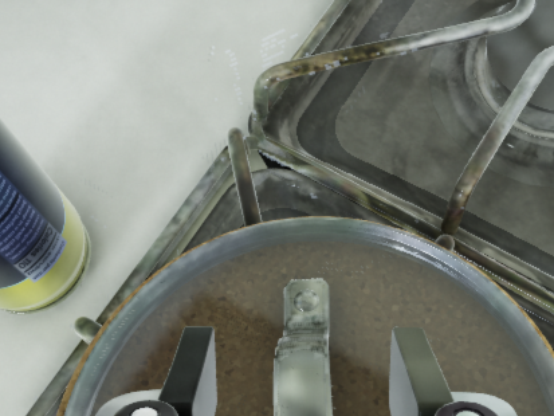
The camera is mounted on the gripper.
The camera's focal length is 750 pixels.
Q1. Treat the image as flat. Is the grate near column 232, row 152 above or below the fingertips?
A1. Above

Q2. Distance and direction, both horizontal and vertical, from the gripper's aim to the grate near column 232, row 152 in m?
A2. Left by 0.027 meters / up by 0.020 meters

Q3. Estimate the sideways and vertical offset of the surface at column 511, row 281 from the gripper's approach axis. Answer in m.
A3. Right by 0.086 meters / down by 0.031 meters

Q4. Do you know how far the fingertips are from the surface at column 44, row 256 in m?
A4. 0.152 meters

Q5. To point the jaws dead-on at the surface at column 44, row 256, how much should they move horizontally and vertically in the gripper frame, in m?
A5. Left by 0.099 meters / down by 0.016 meters

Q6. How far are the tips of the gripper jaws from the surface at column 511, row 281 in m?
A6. 0.155 meters

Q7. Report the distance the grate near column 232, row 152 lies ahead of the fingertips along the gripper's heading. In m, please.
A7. 0.139 meters

